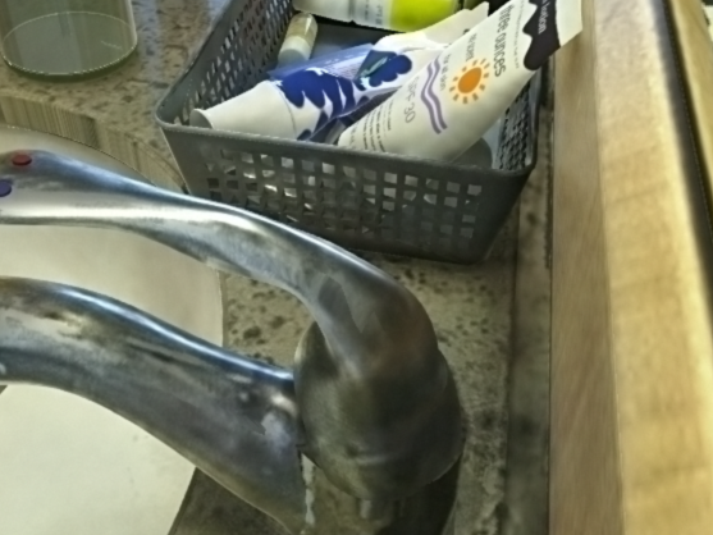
Looking at the faucet seen at (x=375, y=352) and the small vial seen at (x=298, y=39), the camera sits closer to the faucet.
The picture puts the toiletry basket seen at (x=483, y=216) at a depth of 0.328m.
Pixel (x=394, y=498) is at a depth of 0.214m.
Of pixel (x=640, y=99) and pixel (x=59, y=100), the lower depth value goes to pixel (x=640, y=99).
The camera is separated from pixel (x=394, y=421) by 0.203m.
The distance from the small vial seen at (x=298, y=39) to the toiletry basket seen at (x=483, y=216) is 0.196m.
